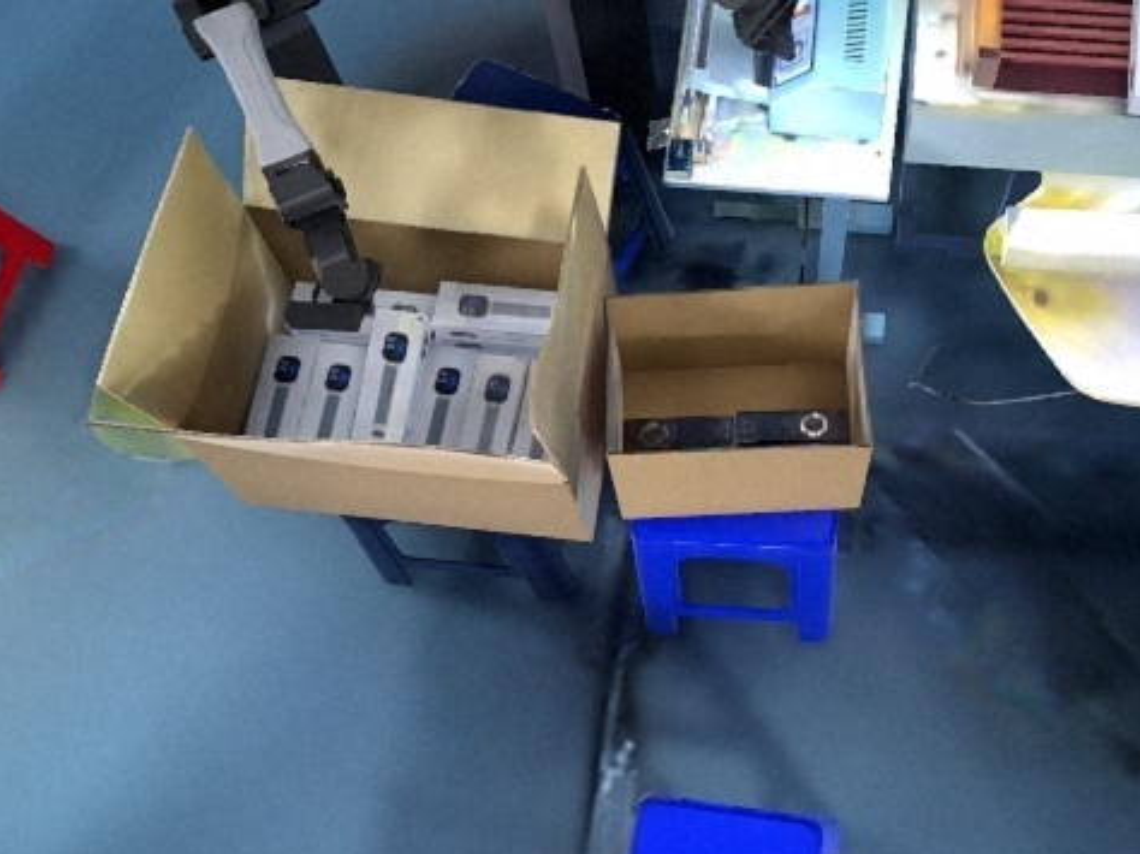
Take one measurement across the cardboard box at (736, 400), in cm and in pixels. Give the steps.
Real span ≈ 34.6 cm
Endpoints: (606, 410), (867, 392)
Span in pixels = √((867 - 606)² + (410 - 392)²) = 262 px
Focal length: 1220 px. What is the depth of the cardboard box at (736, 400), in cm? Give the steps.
Distance = focal length × real span / span in pixels = 1220 × 34.6 / 262 = 161.1 cm
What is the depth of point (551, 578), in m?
2.12
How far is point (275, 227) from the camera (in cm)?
176.8
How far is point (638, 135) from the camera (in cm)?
249.6
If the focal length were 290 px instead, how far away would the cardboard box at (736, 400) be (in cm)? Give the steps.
Distance = focal length × real span / span in pixels = 290 × 34.6 / 262 = 38.3 cm
